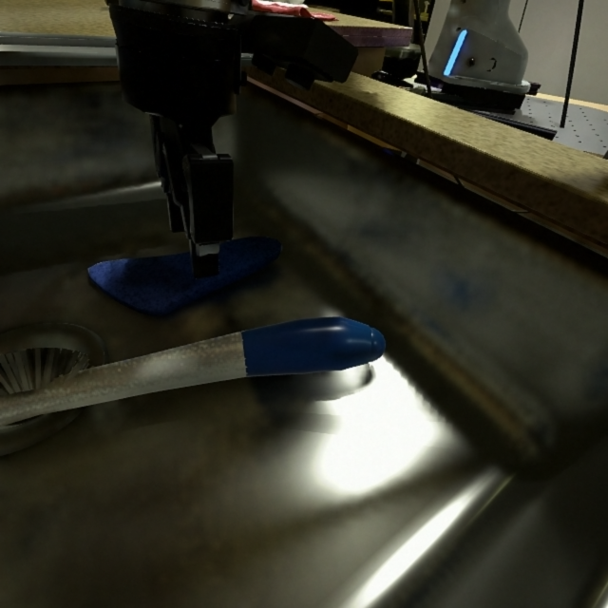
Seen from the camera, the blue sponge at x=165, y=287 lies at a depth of 314mm.
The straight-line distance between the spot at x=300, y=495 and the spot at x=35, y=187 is 451mm.
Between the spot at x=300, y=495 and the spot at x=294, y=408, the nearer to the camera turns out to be the spot at x=300, y=495.
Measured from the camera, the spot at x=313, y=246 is 393mm away.
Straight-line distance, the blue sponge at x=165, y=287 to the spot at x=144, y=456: 149mm.
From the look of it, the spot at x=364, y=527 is 198mm from the camera.
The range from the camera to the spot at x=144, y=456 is 219mm.
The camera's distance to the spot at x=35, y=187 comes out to 407mm.
